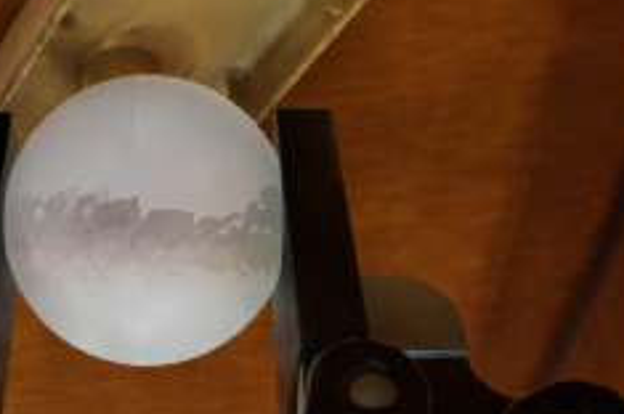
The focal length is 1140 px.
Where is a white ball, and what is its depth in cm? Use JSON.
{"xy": [155, 168], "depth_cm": 12.7}
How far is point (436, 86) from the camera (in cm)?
20.0
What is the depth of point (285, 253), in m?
0.132
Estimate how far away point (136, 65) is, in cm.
17.5
